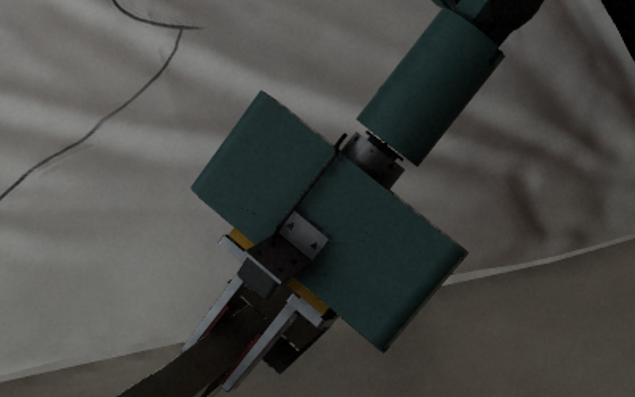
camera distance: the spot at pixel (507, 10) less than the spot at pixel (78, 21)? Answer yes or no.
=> yes
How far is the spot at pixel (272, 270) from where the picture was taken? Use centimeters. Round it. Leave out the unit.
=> 51
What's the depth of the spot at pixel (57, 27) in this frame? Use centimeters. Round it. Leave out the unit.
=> 80
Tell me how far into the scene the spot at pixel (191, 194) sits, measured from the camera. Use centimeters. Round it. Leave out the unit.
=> 72
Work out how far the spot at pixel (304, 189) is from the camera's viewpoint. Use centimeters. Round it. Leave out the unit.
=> 54
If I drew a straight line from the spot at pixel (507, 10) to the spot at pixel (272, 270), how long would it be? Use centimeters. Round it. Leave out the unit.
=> 20
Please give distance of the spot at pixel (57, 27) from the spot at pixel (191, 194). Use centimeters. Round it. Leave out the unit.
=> 21
